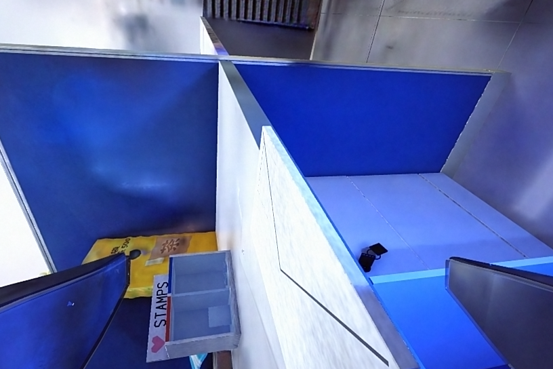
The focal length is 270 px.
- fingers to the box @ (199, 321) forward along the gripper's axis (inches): 10
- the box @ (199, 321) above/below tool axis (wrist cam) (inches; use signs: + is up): -8
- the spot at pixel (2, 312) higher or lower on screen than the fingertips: lower
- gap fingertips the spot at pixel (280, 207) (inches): 3
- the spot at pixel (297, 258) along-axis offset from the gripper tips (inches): 2
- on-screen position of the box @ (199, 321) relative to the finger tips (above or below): below
